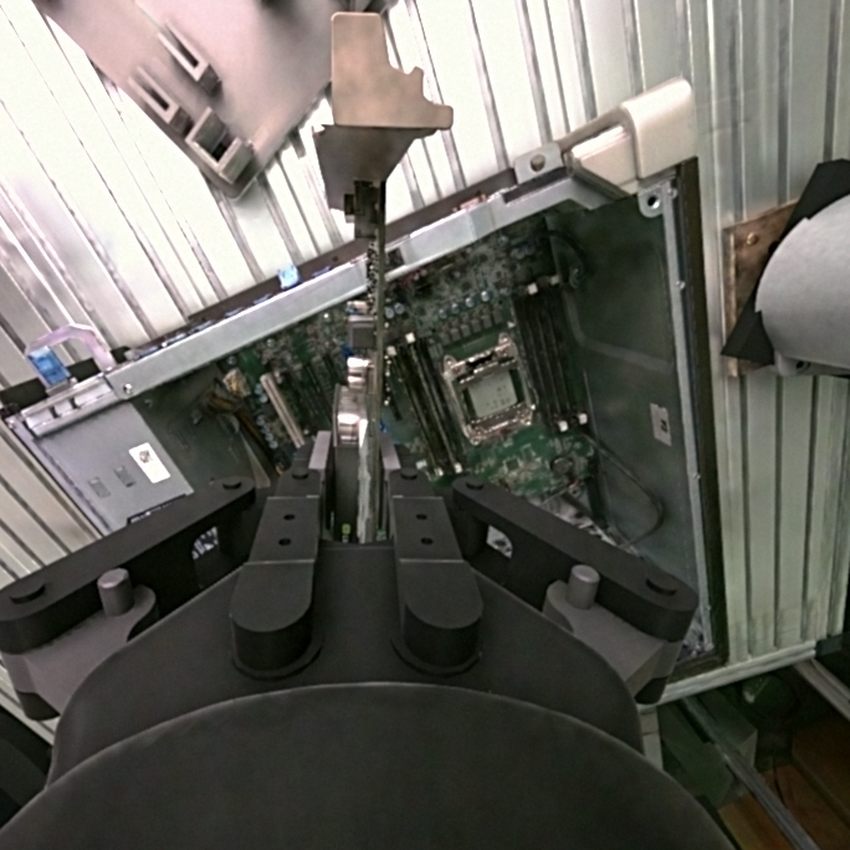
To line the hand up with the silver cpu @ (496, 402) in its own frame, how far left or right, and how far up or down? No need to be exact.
14 cm to the right; 5 cm down.
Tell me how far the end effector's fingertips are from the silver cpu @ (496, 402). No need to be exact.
About 28 cm.
